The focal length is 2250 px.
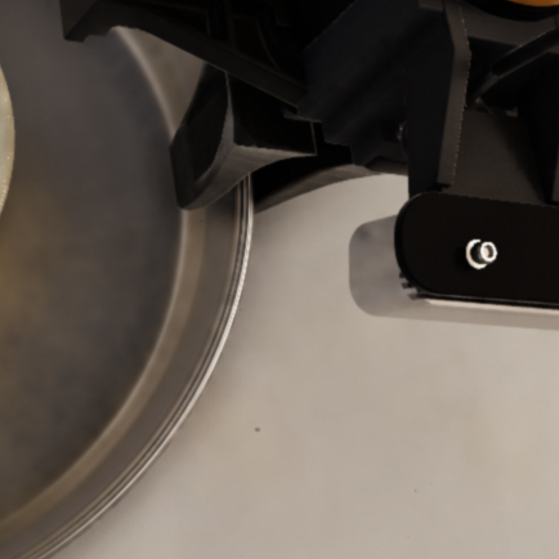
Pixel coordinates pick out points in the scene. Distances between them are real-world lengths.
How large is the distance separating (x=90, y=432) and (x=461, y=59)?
0.168m

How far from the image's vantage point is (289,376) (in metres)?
0.632

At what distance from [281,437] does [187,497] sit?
31 millimetres

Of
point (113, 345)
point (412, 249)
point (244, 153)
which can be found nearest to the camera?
point (412, 249)

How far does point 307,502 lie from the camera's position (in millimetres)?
617

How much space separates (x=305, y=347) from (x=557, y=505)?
0.082 m

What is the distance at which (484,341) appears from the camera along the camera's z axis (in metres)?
0.636

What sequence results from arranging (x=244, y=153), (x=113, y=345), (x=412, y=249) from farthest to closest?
(x=113, y=345)
(x=244, y=153)
(x=412, y=249)

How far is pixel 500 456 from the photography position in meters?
0.623

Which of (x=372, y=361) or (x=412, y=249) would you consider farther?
(x=372, y=361)

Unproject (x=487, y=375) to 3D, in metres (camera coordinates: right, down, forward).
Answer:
(0.058, 0.027, 0.632)

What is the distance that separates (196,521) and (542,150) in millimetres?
152

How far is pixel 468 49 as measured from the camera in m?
0.514

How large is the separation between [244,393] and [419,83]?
0.456ft

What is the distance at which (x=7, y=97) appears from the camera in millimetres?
596

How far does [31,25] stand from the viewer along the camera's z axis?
2.203 feet

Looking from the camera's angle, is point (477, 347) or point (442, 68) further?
point (477, 347)

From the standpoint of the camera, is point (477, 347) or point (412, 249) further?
point (477, 347)

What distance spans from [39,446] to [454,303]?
0.507 feet

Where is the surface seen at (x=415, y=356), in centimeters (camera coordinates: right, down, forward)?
(3.8, 2.2, 63.5)

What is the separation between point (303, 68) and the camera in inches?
21.79

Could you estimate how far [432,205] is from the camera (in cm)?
50.9

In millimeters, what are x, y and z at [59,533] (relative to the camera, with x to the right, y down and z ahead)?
(-57, 66, 588)
